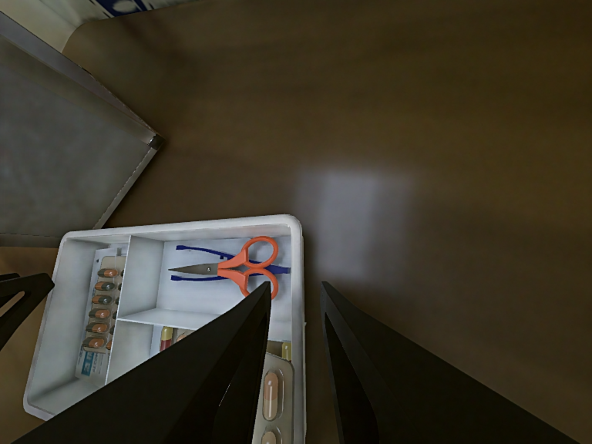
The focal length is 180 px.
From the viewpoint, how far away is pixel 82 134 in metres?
0.157

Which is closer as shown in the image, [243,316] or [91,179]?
[243,316]

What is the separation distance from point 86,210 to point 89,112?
0.327ft

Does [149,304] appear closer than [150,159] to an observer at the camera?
Yes

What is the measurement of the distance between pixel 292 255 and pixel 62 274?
0.227 m

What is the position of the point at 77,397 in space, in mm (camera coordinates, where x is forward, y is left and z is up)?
(151, 181, -145)

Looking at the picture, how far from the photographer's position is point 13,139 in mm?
134

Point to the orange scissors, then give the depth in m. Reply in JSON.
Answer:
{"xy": [216, 270], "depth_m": 0.139}

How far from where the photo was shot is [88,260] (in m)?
0.186

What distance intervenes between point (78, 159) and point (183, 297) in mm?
157

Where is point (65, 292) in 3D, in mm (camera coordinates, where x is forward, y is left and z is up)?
(171, 215, -66)

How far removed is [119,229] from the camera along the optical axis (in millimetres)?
152

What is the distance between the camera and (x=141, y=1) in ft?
0.894

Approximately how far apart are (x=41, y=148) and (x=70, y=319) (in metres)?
0.153

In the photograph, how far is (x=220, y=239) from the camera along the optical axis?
16.0 cm

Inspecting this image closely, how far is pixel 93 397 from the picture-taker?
2.8cm

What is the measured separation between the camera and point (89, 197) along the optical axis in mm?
186

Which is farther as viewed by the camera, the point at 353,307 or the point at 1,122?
the point at 1,122
